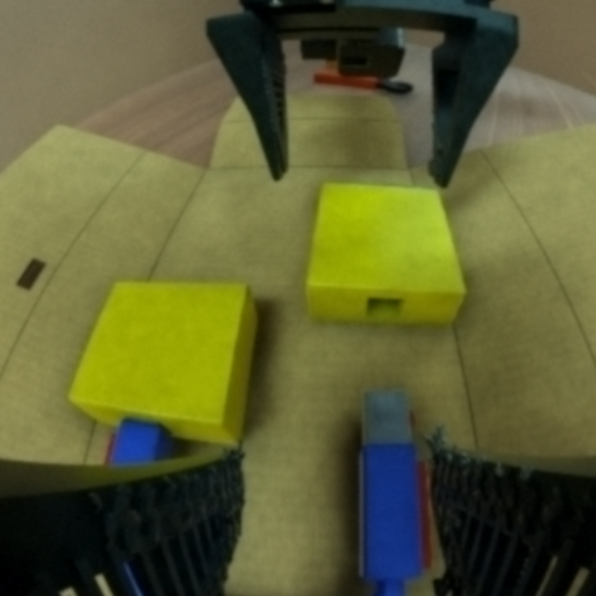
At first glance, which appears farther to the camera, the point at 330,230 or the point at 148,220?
the point at 148,220

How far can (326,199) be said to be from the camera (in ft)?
0.530

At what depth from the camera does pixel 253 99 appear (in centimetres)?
12.0

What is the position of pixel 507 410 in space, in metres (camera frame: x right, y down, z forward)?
(0.076, 0.043, 0.106)

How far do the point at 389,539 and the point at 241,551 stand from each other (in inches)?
1.90

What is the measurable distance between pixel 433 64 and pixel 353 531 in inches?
8.16

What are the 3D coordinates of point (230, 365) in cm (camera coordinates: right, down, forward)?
(-2.2, 2.2, 10.9)

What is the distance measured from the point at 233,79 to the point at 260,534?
163mm

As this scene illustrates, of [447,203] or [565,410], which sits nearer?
[565,410]

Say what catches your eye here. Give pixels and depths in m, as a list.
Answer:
- yellow block [212, 327]: 0.118 m
- cable connector [381, 471]: 0.088 m

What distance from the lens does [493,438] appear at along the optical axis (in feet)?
0.337

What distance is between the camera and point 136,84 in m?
0.451

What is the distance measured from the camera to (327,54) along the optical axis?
0.179 meters

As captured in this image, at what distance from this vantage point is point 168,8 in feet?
1.335

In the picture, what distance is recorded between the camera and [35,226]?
0.509 feet

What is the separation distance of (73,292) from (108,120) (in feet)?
1.143

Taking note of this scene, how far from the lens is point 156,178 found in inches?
8.37

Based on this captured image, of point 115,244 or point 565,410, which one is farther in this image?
point 115,244
